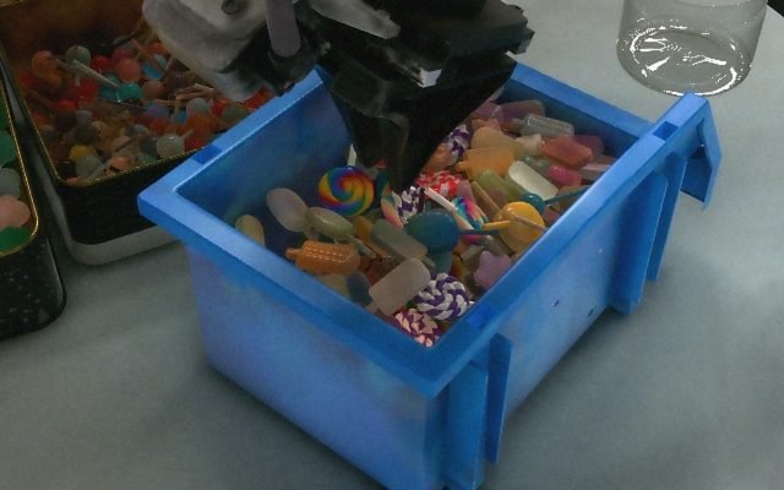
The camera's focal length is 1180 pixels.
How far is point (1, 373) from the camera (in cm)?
55.6
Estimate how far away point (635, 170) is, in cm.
48.7
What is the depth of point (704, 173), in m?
0.594
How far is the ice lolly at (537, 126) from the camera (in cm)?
59.0
